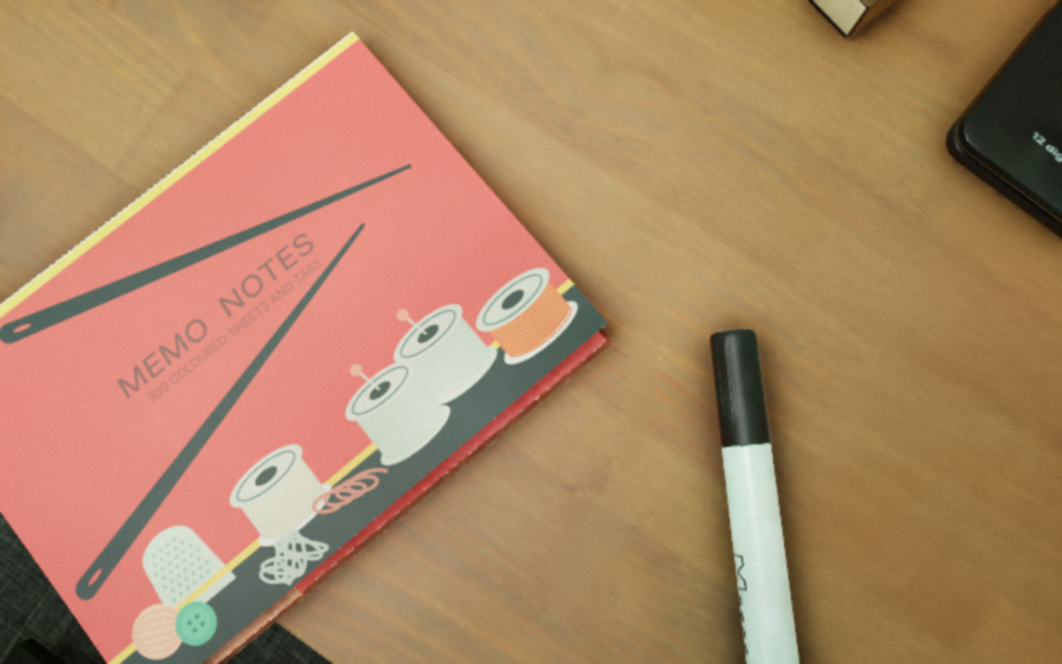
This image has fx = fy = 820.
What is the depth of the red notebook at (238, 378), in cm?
25.0
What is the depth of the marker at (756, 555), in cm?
24.1
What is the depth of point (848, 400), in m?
0.259
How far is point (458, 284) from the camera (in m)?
0.254
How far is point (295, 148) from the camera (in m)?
0.265
